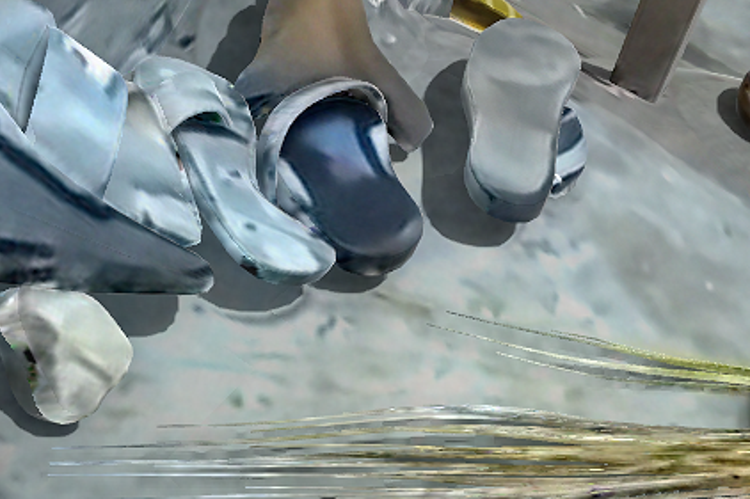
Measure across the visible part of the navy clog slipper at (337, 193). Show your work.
True size ≈ 14.0 cm
Edge pixels: (303, 88), (364, 274)
Size in the image = √((364 - 303)² + (274 - 88)²) = 196 px
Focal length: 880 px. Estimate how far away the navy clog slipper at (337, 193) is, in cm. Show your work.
Distance from the camera = focal length × true size / size in the image = 880 × 14.0 / 196 = 62.9 cm
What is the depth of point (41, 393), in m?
0.470
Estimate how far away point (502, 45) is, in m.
0.751
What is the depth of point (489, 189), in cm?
62.0
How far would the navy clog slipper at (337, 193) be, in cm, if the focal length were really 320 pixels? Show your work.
Distance from the camera = focal length × true size / size in the image = 320 × 14.0 / 196 = 22.9 cm
